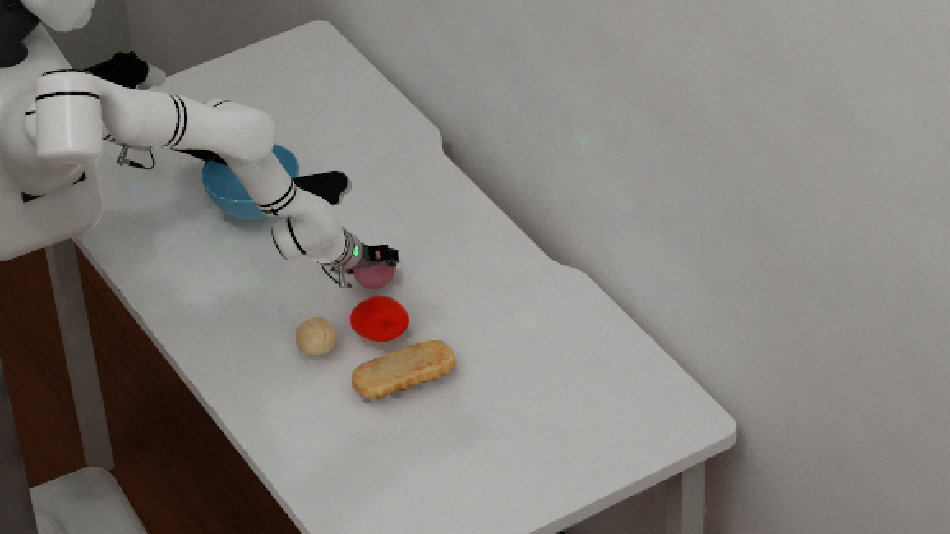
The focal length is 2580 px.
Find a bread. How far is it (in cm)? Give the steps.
Location: (377, 386)
Edges: (352, 386), (453, 353)
Span in the image = sqrt((453 - 352)^2 + (386 - 353)^2) = 106 px
True span ≈ 15.4 cm
Depth = focal length * true span / span in the image = 2580 * 15.4 / 106 = 374.8 cm
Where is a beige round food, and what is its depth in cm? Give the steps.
Location: (313, 334)
Edges: (302, 349), (330, 322)
Span in the image = sqrt((330 - 302)^2 + (349 - 322)^2) = 39 px
True span ≈ 5.7 cm
Depth = focal length * true span / span in the image = 2580 * 5.7 / 39 = 377.1 cm
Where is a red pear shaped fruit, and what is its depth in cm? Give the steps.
Location: (367, 317)
Edges: (350, 318), (409, 318)
Span in the image = 409 - 350 = 59 px
True span ≈ 8.6 cm
Depth = focal length * true span / span in the image = 2580 * 8.6 / 59 = 376.1 cm
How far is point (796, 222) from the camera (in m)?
3.258
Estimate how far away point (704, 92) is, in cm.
334.5
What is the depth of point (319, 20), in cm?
438.1
